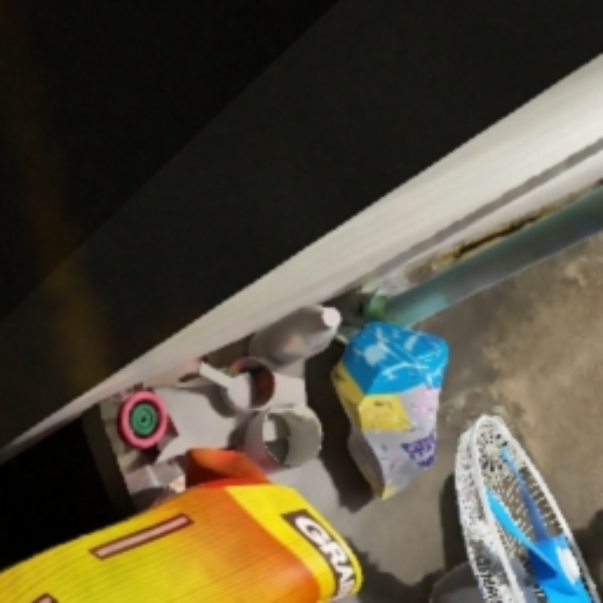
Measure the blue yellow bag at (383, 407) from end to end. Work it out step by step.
Real size: about 21.7 cm
Edges: (373, 492), (394, 324)
Apparent size = sqrt((394 - 373)^2 + (492 - 324)^2) = 169 px
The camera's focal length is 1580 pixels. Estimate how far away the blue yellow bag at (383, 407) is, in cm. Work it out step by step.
Depth = focal length * real size / apparent size = 1580 * 21.7 / 169 = 202.9 cm
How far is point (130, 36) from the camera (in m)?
1.268
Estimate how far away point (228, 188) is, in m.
1.223
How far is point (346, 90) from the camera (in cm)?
103.8
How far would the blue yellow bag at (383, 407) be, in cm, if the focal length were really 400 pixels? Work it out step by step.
Depth = focal length * real size / apparent size = 400 * 21.7 / 169 = 51.4 cm
